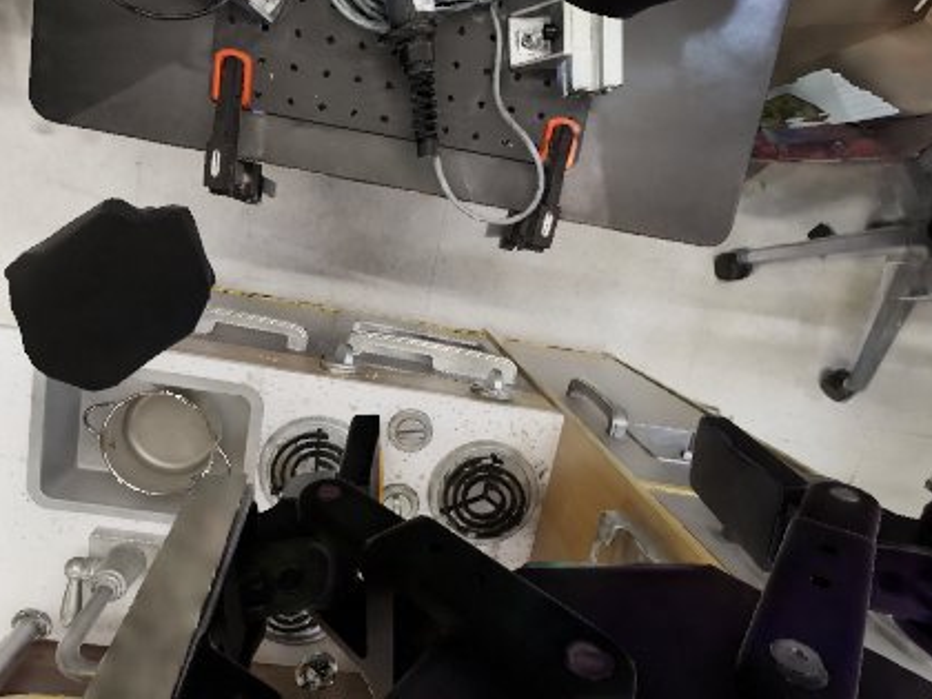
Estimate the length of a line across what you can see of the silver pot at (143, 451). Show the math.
Actual size ≈ 13.3 cm
Edges: (142, 390), (174, 494)
Apparent size = √((174 − 142)² + (494 − 390)²) = 109 px
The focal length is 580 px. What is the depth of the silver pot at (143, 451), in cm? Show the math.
Distance = focal length × actual size ÷ apparent size = 580 × 13.3 ÷ 109 = 70.8 cm
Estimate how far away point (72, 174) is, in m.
1.131
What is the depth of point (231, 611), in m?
0.098
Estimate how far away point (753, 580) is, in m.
0.387
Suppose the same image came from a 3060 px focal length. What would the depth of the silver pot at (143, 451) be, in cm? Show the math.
Distance = focal length × actual size ÷ apparent size = 3060 × 13.3 ÷ 109 = 373.4 cm
